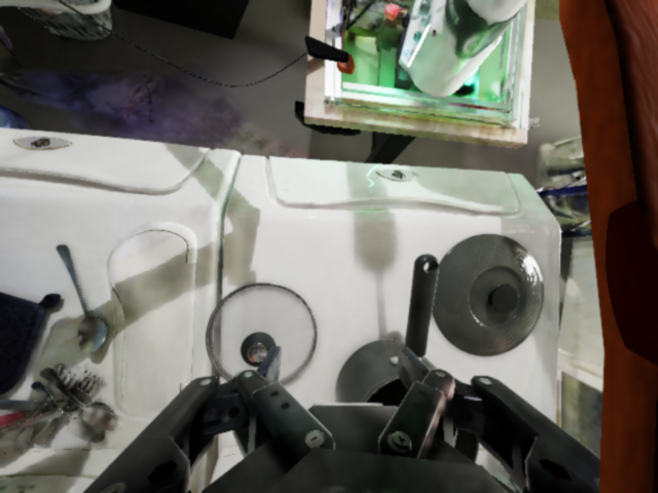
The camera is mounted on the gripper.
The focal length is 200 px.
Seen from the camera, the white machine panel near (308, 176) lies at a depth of 41 centimetres.
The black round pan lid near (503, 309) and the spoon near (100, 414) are 71 centimetres apart.
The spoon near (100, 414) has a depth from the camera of 32 centimetres.
